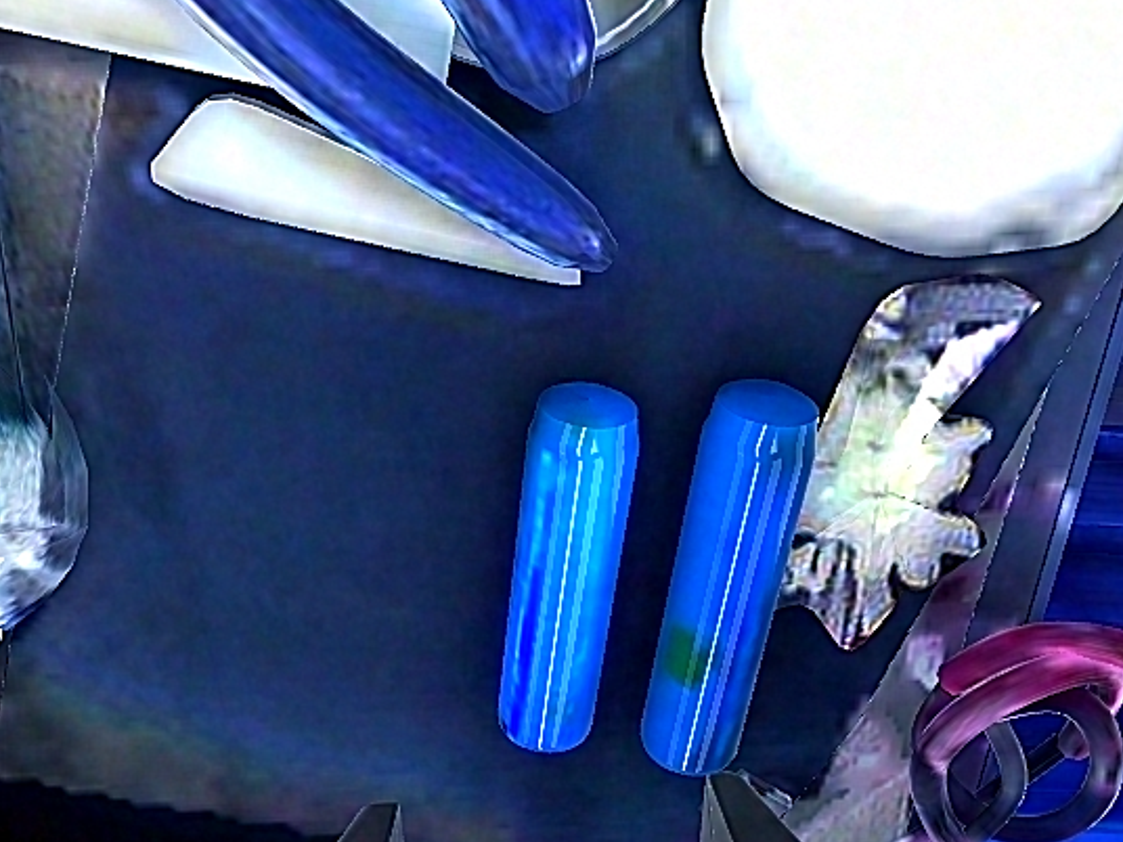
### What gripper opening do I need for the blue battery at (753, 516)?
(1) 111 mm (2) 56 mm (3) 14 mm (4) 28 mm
(3)

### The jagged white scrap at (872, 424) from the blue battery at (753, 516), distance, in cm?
2.1 cm

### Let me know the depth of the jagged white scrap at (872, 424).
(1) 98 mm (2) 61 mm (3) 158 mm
(3)

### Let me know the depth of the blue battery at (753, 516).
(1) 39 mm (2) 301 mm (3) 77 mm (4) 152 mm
(4)

